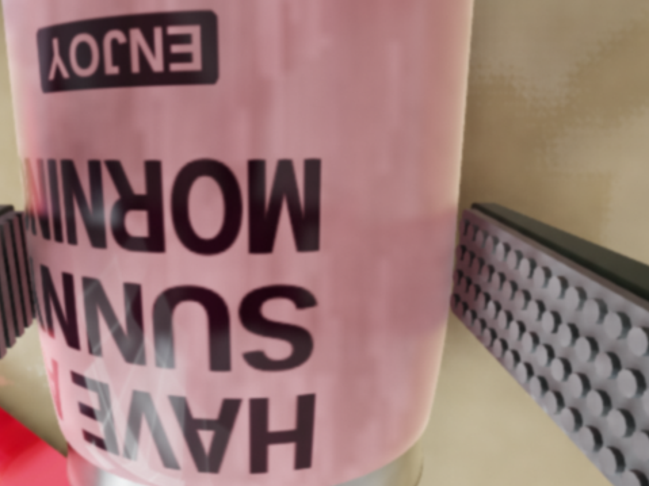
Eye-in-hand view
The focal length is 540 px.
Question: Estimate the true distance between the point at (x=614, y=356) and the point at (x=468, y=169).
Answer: 0.082 m

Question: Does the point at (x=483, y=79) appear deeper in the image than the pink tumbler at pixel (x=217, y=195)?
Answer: Yes

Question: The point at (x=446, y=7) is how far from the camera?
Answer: 0.082 m

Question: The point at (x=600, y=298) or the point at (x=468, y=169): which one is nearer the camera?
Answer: The point at (x=600, y=298)

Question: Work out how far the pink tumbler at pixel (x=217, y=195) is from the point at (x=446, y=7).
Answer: 0.043 m

